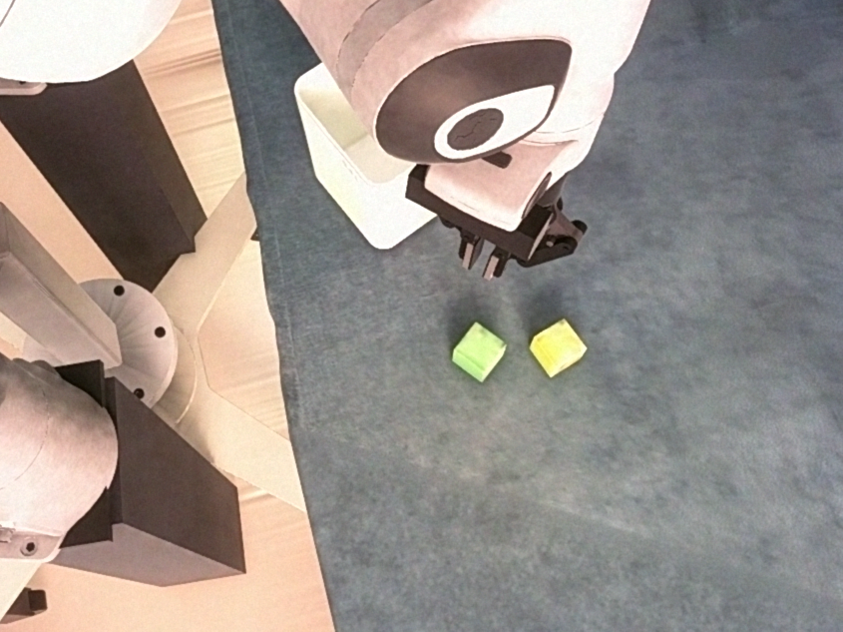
<question>Check whether the width of the green cube at x=487, y=347 is under 8.6 cm.</question>
<answer>Yes.</answer>
<question>What is the direct line distance between the green cube at x=487, y=347 and the yellow cube at x=564, y=344 (centimetres)?</question>
<answer>About 7.0 cm apart.</answer>
<question>What's the camera depth reading for the yellow cube at x=564, y=344 (centimetres)?</question>
<answer>The camera is 84.7 cm from the yellow cube at x=564, y=344.</answer>
